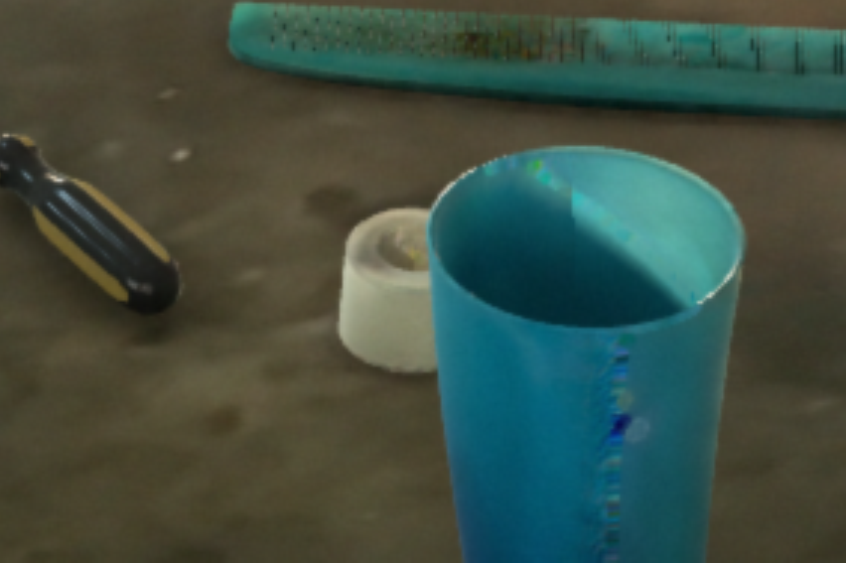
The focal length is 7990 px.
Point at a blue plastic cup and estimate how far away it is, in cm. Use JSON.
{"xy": [567, 448], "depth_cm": 193.4}
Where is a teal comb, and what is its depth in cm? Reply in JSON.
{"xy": [799, 93], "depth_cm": 222.8}
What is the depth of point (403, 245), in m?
2.133
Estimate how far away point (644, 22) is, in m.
2.256
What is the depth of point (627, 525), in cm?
195.1
